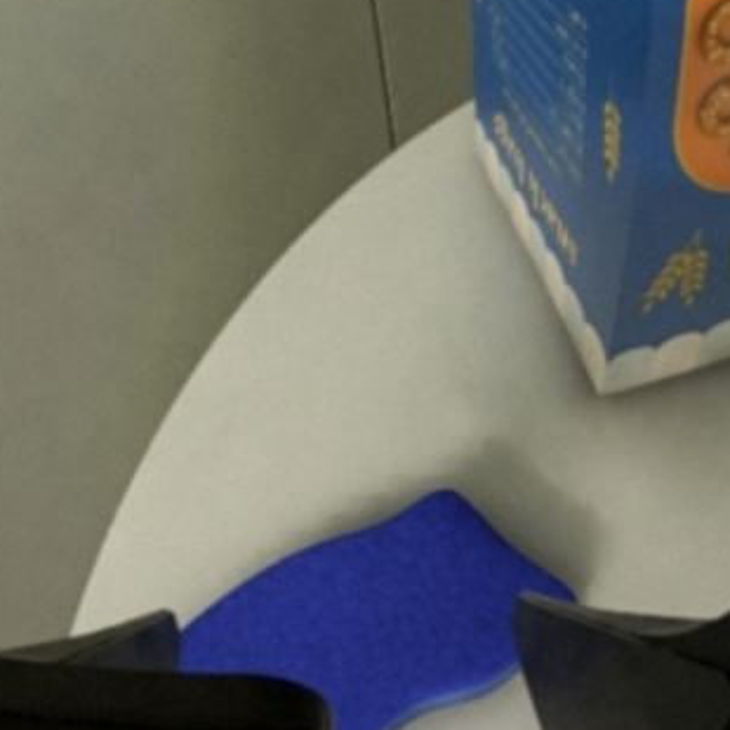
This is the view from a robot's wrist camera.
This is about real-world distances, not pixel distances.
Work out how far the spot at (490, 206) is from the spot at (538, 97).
about 104 mm

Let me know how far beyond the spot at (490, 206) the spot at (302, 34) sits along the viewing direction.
about 273 mm

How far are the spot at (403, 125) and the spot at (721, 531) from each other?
about 697 mm

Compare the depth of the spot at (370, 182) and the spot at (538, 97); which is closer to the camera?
the spot at (538, 97)

